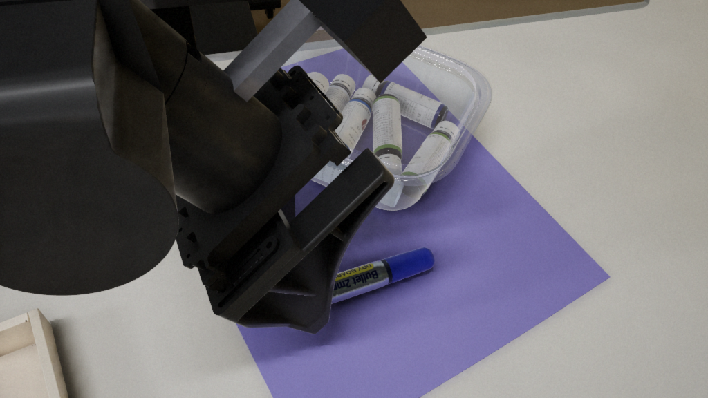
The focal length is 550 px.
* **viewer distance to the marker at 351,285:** 37.7 centimeters
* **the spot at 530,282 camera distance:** 41.1 centimeters
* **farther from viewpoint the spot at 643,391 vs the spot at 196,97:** the spot at 643,391
